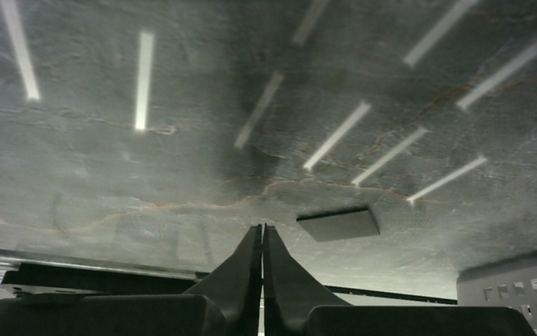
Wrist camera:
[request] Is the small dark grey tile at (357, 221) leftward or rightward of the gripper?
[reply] right
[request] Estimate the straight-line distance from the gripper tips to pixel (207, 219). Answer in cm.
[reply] 4.4 centimeters
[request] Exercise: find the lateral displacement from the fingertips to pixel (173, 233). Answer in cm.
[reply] 5.4 centimeters left
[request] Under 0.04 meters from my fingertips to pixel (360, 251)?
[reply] no
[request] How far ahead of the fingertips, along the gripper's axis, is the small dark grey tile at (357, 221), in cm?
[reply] 1.5 centimeters
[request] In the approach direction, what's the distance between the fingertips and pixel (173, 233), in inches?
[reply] 1.0 inches
